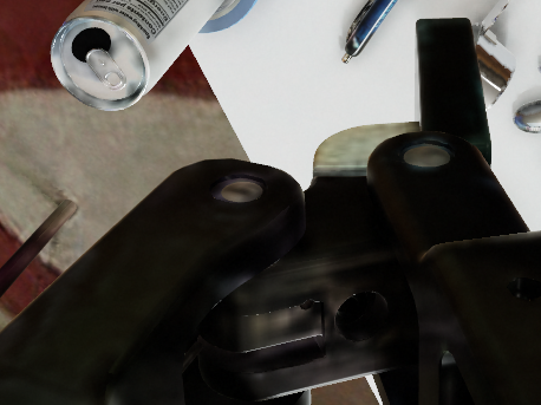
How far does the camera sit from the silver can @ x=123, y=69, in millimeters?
651mm
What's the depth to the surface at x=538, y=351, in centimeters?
9.0cm
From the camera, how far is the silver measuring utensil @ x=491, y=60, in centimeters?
71.3cm
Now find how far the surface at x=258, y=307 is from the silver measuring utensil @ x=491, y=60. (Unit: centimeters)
61.2cm
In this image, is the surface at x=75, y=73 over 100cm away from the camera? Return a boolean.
False
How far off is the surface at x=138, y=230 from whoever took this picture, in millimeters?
115mm
